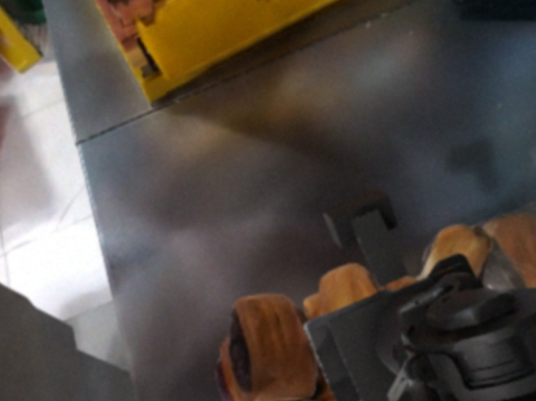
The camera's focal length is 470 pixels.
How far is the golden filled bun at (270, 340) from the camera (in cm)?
49.2
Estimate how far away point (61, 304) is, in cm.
146.5
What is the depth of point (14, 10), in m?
2.253
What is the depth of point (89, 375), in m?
0.822
